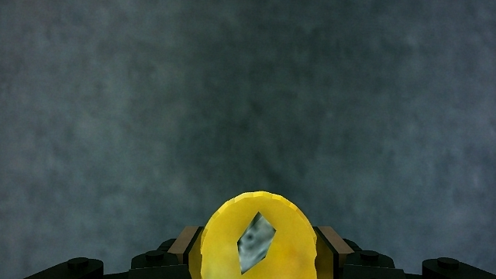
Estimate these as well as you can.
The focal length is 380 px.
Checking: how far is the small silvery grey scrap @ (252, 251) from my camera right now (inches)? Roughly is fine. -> About 6 in
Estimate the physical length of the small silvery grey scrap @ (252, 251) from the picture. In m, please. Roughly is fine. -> About 0.02 m
